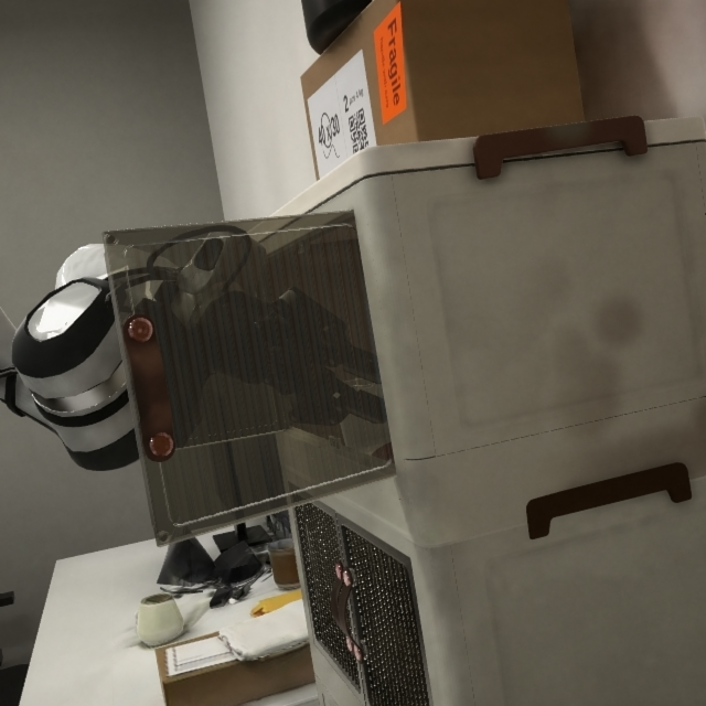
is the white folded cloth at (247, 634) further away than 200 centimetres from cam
No.
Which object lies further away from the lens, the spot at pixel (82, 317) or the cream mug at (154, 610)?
The cream mug at (154, 610).
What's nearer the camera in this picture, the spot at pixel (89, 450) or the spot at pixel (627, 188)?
The spot at pixel (627, 188).
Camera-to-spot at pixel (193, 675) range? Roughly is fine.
152 centimetres.
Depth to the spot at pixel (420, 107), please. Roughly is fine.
69 centimetres.
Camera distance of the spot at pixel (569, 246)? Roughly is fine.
62 centimetres.
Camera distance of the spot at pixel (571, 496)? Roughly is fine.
62 centimetres.
